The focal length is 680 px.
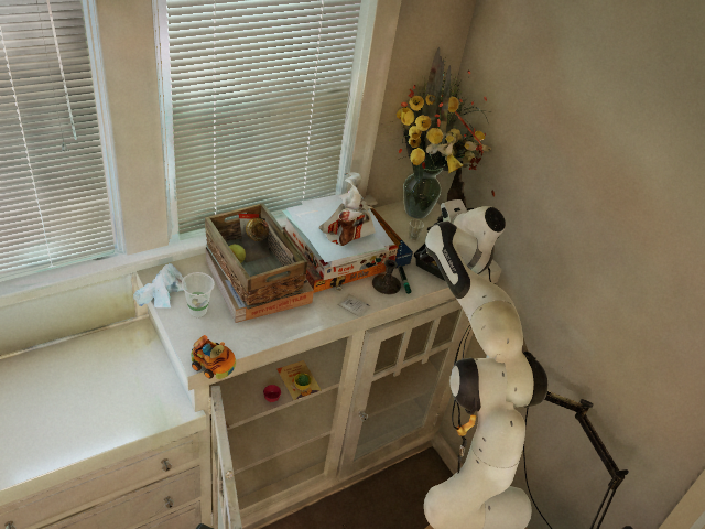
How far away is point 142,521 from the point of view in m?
2.231

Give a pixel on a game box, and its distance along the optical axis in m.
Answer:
[234,299], 1.998 m

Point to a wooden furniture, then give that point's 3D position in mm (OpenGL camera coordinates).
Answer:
[57,503], at (-831, -673, -1927)

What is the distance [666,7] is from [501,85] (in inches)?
23.92

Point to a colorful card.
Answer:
(290,375)

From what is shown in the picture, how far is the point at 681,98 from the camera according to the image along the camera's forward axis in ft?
5.312

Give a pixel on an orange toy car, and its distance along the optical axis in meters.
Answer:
(223, 366), 1.820 meters

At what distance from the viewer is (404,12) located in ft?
6.637

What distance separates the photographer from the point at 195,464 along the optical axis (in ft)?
7.148

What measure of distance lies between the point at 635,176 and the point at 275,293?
1033 millimetres

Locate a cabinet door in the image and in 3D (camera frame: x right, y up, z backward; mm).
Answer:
[408,387], at (212, -468, -2599)

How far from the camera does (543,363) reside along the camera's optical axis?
90.20 inches

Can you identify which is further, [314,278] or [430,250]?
[314,278]

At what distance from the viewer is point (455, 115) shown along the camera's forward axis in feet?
7.451

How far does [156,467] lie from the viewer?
6.785 ft

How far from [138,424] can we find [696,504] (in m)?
1.563

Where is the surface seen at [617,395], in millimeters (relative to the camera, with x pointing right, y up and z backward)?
(791, -390, -2039)

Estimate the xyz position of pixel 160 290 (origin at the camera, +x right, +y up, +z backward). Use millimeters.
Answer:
(-568, -76, -2017)

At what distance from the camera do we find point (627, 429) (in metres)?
2.040

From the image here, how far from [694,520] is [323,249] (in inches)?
51.11

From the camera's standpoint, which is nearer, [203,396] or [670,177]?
[670,177]

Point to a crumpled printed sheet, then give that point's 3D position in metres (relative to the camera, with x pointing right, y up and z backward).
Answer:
[340,227], at (-0.037, 0.118, -2.179)
